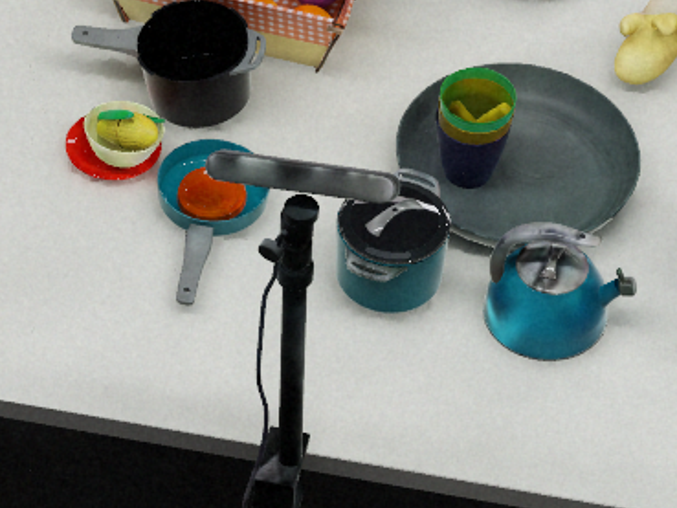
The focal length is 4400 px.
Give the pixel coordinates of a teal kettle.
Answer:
(509,298)

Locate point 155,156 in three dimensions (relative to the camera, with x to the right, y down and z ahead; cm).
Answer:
(-18.7, -9.9, 448.3)

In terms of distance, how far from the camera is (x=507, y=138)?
443.9cm

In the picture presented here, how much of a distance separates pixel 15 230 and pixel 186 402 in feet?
0.915

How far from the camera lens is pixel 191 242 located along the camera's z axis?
439.0 cm

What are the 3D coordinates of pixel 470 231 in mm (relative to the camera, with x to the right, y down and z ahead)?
(132, -22, 4400)

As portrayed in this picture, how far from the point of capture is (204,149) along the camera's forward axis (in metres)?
4.486

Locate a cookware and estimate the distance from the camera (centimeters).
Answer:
(384, 237), 431.7 centimeters

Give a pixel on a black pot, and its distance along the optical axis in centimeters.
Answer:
(189,88), 446.3 centimeters

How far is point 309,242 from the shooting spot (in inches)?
156.87

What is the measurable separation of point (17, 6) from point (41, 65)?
8.9cm

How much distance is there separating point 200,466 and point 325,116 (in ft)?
2.578

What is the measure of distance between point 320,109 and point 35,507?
0.822m

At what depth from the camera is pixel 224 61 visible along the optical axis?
4.573 metres

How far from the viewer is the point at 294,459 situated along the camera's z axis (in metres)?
4.217

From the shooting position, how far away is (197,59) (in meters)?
4.578

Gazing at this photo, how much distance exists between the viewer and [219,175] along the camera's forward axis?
394.4cm
